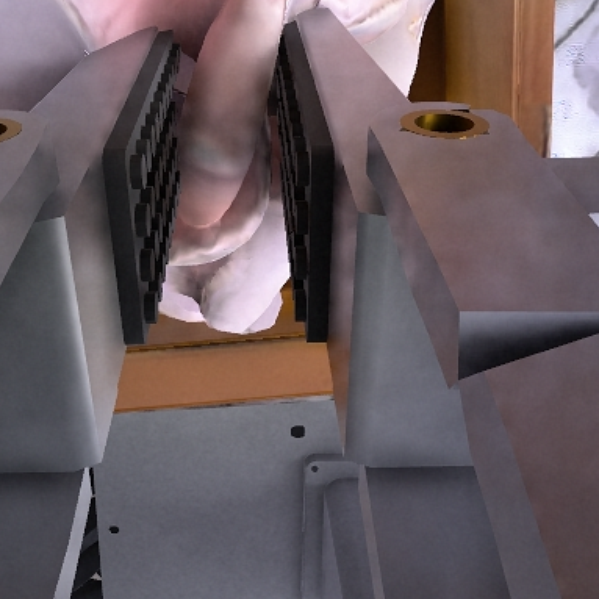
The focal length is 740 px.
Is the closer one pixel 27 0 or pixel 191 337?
pixel 27 0

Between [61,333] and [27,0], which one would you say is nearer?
[61,333]

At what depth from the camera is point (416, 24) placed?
0.620ft

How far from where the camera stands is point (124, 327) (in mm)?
70

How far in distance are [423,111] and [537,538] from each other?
0.122 feet

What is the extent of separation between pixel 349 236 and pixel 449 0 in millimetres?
209

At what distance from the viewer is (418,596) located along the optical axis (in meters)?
0.051

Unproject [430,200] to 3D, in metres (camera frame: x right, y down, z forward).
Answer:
(0.007, -0.005, 0.040)

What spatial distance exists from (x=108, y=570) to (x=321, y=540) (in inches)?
7.94

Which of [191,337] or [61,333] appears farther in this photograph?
[191,337]

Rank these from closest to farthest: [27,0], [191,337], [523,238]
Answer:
1. [523,238]
2. [27,0]
3. [191,337]

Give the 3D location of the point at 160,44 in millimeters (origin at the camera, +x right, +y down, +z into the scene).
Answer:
(-18, -33, 94)

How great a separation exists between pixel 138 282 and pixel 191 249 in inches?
1.57

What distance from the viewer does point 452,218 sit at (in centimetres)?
3.8

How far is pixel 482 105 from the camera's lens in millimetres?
215

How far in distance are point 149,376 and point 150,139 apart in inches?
4.47

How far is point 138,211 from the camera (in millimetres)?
66

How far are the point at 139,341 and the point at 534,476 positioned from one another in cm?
5.3

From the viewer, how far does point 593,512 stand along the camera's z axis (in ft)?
0.072

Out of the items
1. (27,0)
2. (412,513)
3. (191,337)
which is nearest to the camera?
(412,513)

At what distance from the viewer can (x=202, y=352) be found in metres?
0.175

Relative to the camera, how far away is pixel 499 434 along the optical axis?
0.026 m

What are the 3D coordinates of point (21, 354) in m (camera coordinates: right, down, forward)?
(-0.020, 0.004, 0.053)
